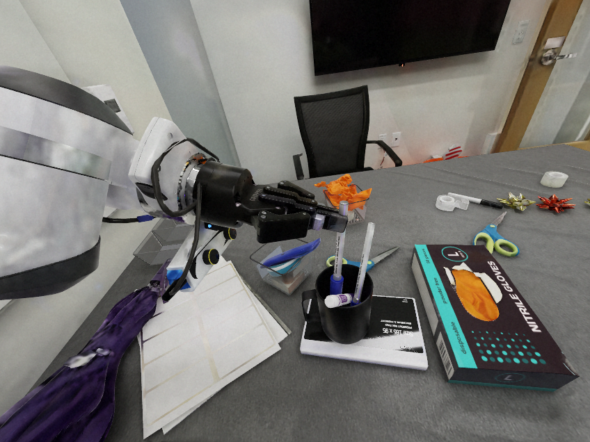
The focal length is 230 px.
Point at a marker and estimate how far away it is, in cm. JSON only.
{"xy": [336, 277], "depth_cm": 32.8}
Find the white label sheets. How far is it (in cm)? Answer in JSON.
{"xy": [202, 339], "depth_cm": 42.2}
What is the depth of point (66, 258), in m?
0.19
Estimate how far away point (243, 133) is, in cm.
191.5
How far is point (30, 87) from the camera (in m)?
0.16
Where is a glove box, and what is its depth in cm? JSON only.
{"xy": [482, 332], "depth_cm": 32.1}
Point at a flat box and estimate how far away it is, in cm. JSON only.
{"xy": [406, 348], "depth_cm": 35.7}
